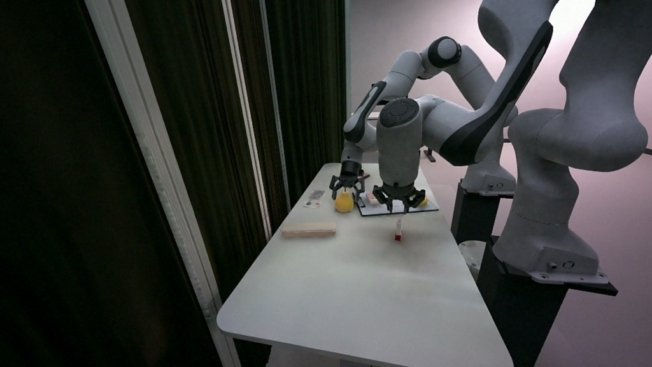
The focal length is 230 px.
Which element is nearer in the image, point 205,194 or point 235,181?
point 205,194

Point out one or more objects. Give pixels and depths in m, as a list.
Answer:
- yellow pear (341, 202): 0.914 m

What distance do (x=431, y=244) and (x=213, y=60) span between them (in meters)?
0.84

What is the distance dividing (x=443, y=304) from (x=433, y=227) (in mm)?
325

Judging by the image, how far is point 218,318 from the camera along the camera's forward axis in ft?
1.73

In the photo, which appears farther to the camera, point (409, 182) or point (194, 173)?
point (194, 173)

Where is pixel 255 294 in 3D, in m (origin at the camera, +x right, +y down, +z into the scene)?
(-0.178, 0.279, 0.586)

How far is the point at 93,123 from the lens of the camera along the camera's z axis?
35.7 cm

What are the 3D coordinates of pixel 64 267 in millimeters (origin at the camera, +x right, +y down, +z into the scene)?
(-387, 124, 343)

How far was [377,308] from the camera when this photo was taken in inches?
20.76

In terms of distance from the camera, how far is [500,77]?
39.1 cm

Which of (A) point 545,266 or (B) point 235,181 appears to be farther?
(B) point 235,181

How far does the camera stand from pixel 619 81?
41.6 centimetres

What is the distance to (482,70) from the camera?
0.87 meters

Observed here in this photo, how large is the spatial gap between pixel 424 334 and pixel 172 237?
570 millimetres

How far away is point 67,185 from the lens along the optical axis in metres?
0.34

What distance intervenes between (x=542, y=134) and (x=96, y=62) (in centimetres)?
84.0

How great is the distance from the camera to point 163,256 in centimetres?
47.7
